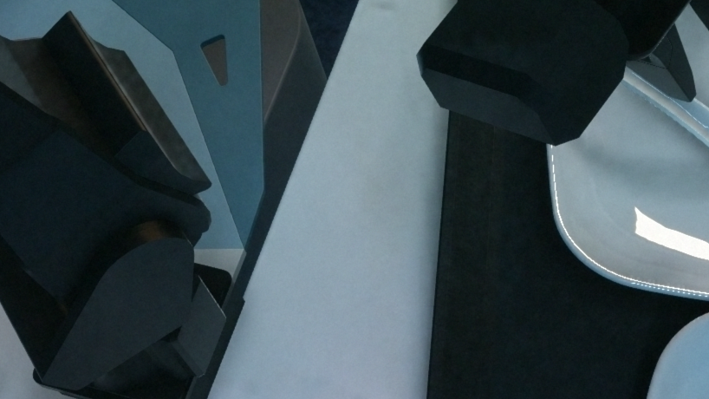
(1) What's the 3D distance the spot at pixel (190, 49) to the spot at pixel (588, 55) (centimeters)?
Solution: 27.9
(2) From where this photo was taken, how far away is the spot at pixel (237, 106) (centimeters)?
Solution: 62.7
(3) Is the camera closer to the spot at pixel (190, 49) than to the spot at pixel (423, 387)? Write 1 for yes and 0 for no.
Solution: 0
